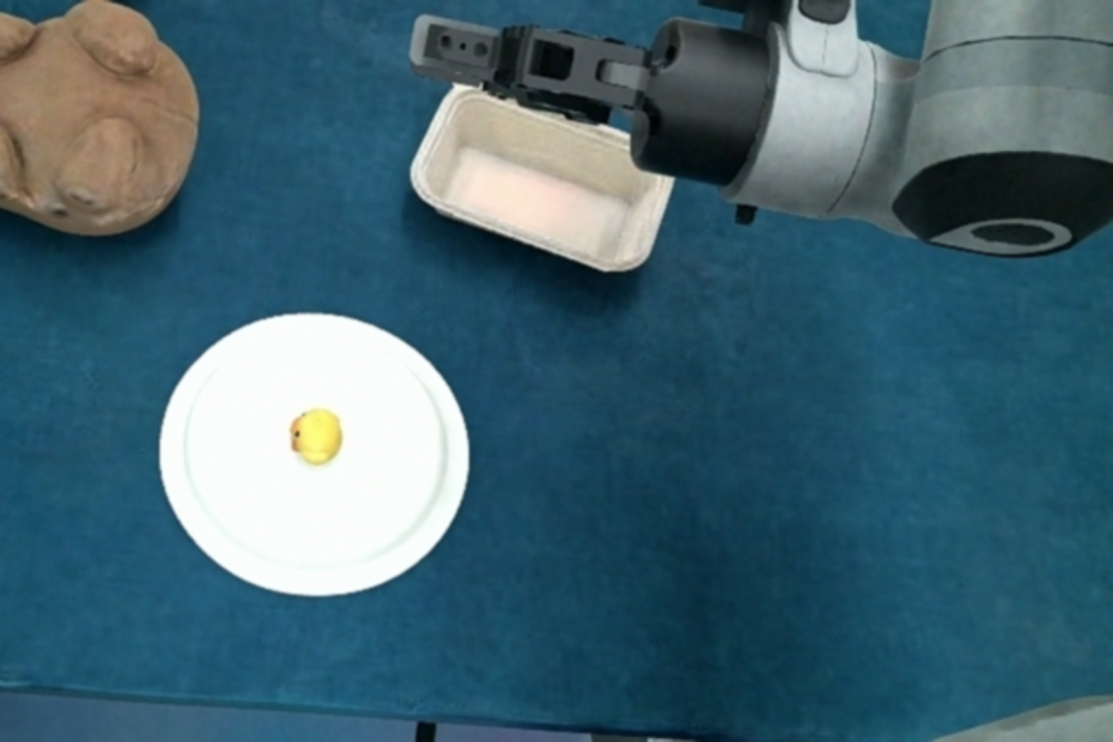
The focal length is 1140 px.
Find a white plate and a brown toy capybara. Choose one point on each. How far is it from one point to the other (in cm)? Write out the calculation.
White plate: pixel (325, 509), depth: about 72.7 cm
Brown toy capybara: pixel (47, 117), depth: about 71.7 cm
Offset across the image: about 30.2 cm
Depth offset = 72.7 - 71.7 = 1.0 cm
Total distance = sqrt(offset across the image^2 + depth offset^2) = sqrt(30.2^2 + 1.0^2) = 30.2 cm
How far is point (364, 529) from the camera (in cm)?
72.4
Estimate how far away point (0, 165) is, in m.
0.71
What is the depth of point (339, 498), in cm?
73.1
